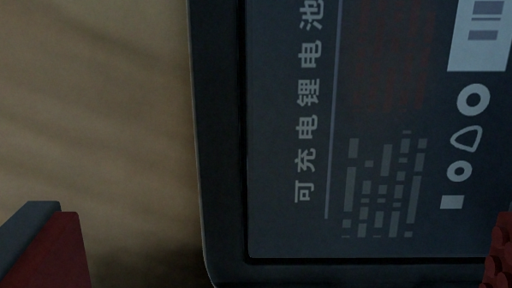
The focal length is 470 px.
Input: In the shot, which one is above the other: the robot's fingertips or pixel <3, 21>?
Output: Pixel <3, 21>.
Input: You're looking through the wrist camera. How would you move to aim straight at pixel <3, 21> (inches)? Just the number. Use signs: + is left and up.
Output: [2, 1]
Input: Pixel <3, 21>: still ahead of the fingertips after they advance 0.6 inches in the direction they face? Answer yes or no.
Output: Yes.
